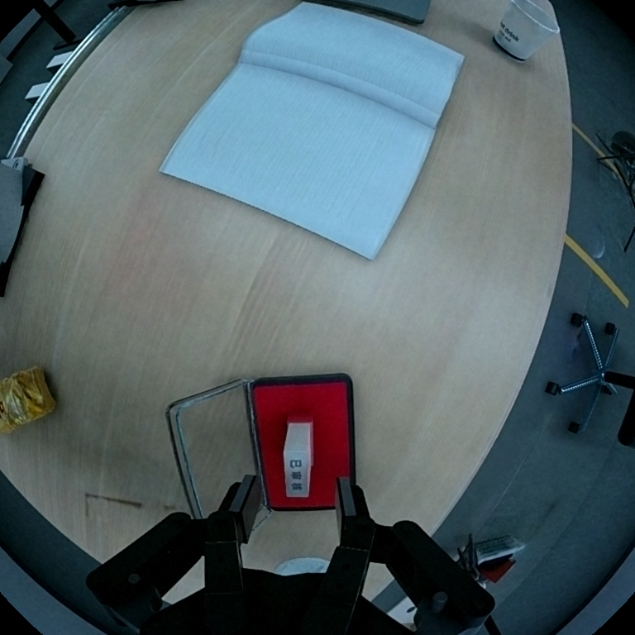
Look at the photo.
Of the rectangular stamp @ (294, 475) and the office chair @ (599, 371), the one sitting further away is the office chair.
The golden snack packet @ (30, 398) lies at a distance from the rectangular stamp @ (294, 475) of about 28.8 centimeters.
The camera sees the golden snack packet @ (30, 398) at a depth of 18.6 centimeters.
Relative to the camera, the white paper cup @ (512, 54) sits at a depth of 20.3 centimeters.
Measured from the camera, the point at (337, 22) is 20.6 centimeters away.
